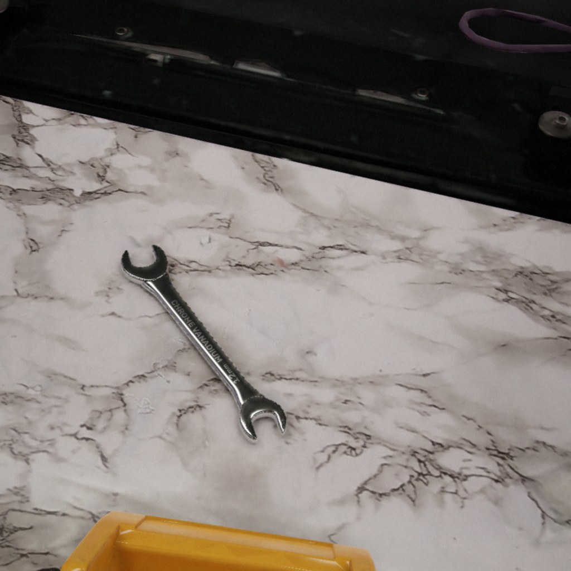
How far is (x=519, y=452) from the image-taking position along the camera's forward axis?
404 mm

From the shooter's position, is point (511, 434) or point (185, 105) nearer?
point (511, 434)

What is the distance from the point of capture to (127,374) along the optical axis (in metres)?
0.42

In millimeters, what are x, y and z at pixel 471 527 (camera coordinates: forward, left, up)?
(378, -94, -122)

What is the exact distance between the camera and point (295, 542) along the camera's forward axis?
0.34 m

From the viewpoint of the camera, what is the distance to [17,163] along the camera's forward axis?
0.51 meters

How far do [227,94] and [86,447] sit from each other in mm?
291

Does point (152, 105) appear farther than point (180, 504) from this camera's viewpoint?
Yes

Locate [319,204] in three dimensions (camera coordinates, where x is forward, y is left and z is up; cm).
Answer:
(50.3, -2.3, 5.5)

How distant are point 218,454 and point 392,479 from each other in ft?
0.30

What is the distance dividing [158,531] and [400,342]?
0.19 metres

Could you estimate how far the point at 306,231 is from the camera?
1.602ft

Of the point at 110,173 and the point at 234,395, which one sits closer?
the point at 234,395

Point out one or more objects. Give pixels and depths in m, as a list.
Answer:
- silver open-end wrench [164, 289]: 0.446 m

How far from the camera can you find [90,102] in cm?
55.6

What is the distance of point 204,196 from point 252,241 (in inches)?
1.97

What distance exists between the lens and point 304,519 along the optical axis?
0.38 metres

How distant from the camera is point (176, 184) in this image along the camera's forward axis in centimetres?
50.6
